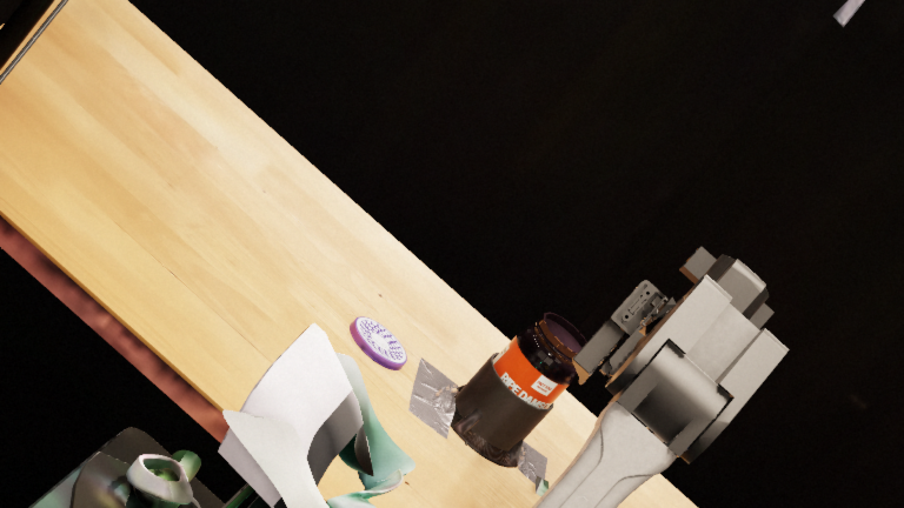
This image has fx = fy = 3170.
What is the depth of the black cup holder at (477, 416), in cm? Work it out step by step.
True size ≈ 13.6 cm
Edges: (417, 367), (534, 428)
Apparent size = sqrt((534 - 417)^2 + (428 - 367)^2) = 132 px
Depth = focal length * true size / apparent size = 3170 * 13.6 / 132 = 326.6 cm
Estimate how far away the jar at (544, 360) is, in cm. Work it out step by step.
True size ≈ 7.0 cm
Edges: (518, 334), (569, 384)
Apparent size = sqrt((569 - 518)^2 + (384 - 334)^2) = 71 px
Depth = focal length * true size / apparent size = 3170 * 7.0 / 71 = 312.5 cm
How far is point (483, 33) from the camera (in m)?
3.53
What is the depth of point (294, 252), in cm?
315.6
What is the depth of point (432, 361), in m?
3.18
